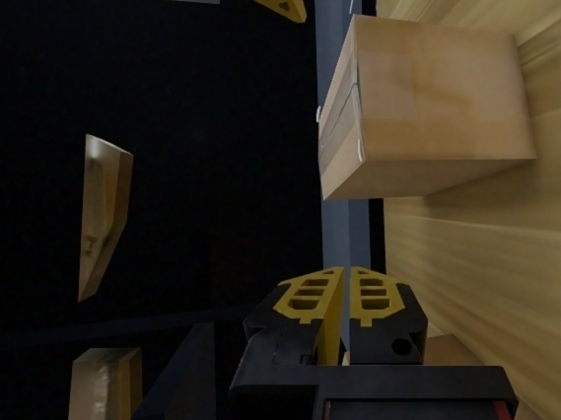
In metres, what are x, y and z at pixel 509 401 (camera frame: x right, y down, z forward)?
(0.055, 0.045, 0.062)

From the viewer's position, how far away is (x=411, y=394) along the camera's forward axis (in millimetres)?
69

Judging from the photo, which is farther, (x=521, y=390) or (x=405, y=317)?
(x=521, y=390)

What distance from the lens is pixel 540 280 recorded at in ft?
0.584

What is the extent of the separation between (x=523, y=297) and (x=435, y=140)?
0.144 metres

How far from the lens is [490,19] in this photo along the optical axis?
0.693ft

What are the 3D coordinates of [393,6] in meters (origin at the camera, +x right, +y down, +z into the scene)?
(0.184, -0.314, 0.423)

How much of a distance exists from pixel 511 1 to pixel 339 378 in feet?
0.928

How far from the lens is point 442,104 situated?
0.180 meters

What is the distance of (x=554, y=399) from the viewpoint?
0.570ft

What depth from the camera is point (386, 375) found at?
0.246 ft

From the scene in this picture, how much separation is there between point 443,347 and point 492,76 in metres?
0.260

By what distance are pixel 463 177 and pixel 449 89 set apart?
0.314 feet

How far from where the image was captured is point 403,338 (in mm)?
88

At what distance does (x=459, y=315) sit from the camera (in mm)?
289

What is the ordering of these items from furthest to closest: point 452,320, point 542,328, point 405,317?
1. point 452,320
2. point 542,328
3. point 405,317
